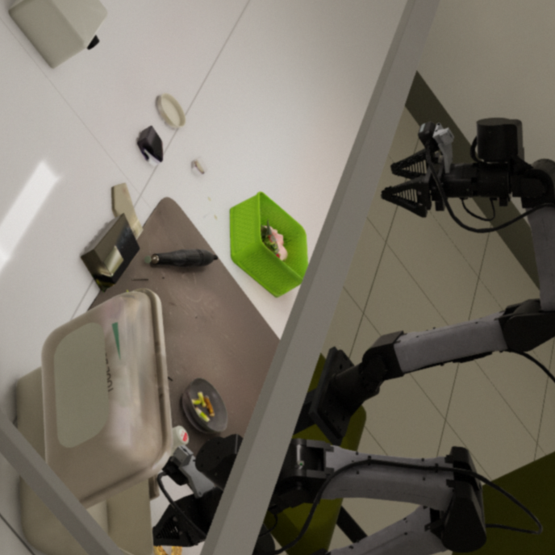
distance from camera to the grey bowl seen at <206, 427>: 3.24 metres
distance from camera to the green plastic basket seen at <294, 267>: 3.71 metres
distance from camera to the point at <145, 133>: 3.53 metres
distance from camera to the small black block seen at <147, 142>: 3.52 metres
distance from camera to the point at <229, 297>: 3.54 metres
